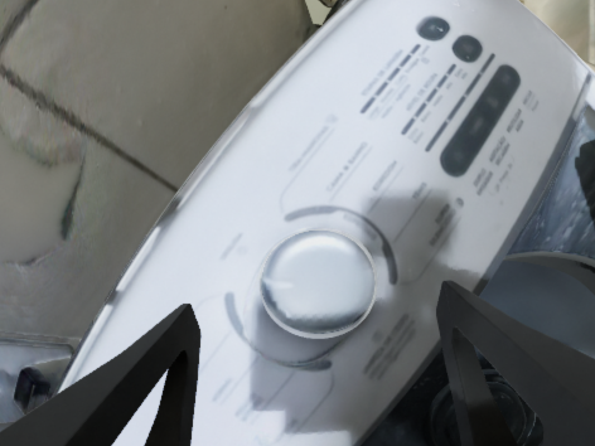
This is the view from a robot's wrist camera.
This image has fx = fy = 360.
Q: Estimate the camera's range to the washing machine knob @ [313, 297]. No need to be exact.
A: Approximately 17cm.
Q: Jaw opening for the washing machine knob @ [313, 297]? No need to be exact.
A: Approximately 6cm.
